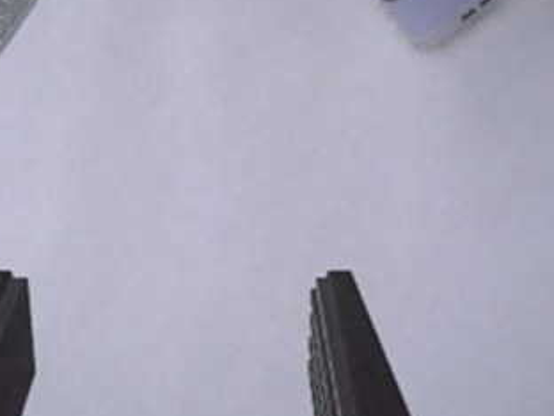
1. I'd like the distance from the camera to the point at (464, 20).
Options: 56.4cm | 33.1cm
56.4cm
2. Which is the far one, the point at (352, 290) or the point at (343, 408)?
Options: the point at (352, 290) | the point at (343, 408)
the point at (352, 290)
3. Which one is closer up, the point at (7, 361) or the point at (466, 18)?
Options: the point at (466, 18) | the point at (7, 361)
the point at (7, 361)
